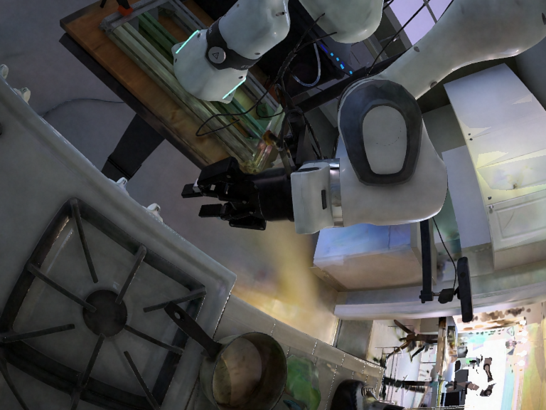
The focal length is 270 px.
Measured in 3D, the distance from the pot @ (255, 382) to the burner grate @ (102, 222) is 379 mm.
The estimated depth of the pot @ (255, 382) from the camera is 421 mm.
Of the burner grate @ (102, 222) and the spot at pixel (237, 346), the more distant from the viewpoint is the spot at pixel (237, 346).
The Euclidean distance from the spot at pixel (237, 346) to the spot at pixel (409, 203) measures 360 mm.
The 3D distance between the spot at pixel (117, 33) and the spot at pixel (507, 24) comes to 633 mm.
Looking through the camera, the spot at pixel (294, 392) is about 448 mm away.
The scene depth at the spot at pixel (117, 33) is 404 mm.
